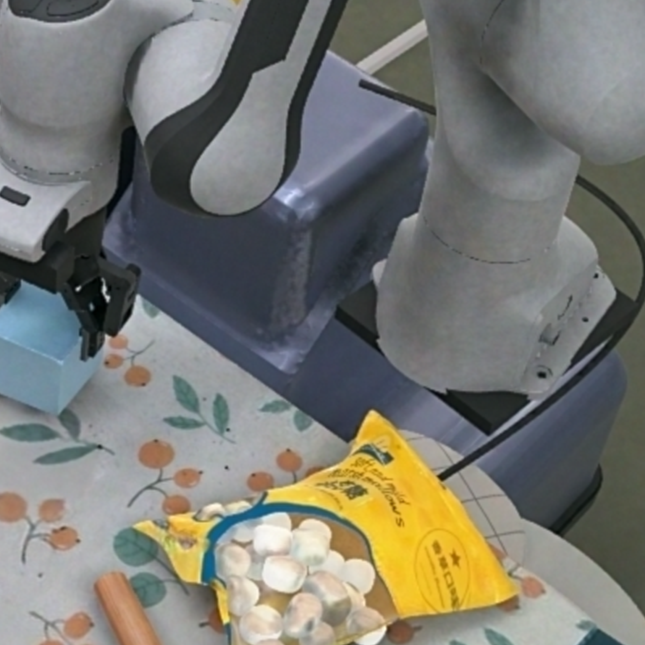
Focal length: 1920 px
The distance from the surface at (59, 576) to the surface at (443, 34) is 0.5 meters.
The estimated depth of the surface at (59, 576) from the camera is 1.4 meters.
The camera is separated from the surface at (152, 532) by 1.4 meters.
The depth of the surface at (564, 637) is 1.4 meters.
Looking through the camera, the surface at (277, 398) is about 1.5 meters away.
The distance from the camera to the surface at (89, 165) is 1.3 meters.
